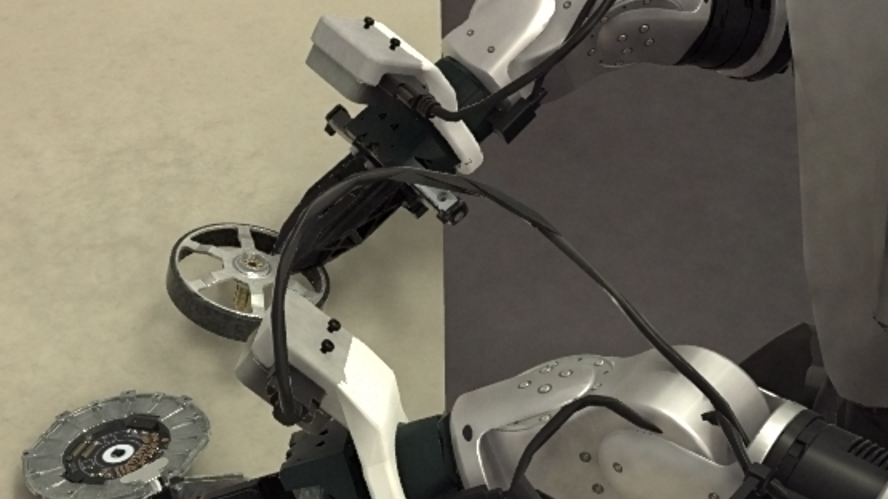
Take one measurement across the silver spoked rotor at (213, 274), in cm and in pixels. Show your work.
Actual span ≈ 5.1 cm
Opposite edges: (169, 263), (263, 287)
Apparent span = sqrt((263 - 169)^2 + (287 - 263)^2) = 97 px
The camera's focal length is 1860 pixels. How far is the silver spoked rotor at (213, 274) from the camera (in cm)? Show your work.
Distance = focal length * actual span / apparent span = 1860 * 5.1 / 97 = 97.8 cm
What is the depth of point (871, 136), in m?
0.762
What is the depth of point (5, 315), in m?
1.025
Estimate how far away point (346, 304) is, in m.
1.018
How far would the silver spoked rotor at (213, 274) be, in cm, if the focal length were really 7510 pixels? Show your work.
Distance = focal length * actual span / apparent span = 7510 * 5.1 / 97 = 394.9 cm
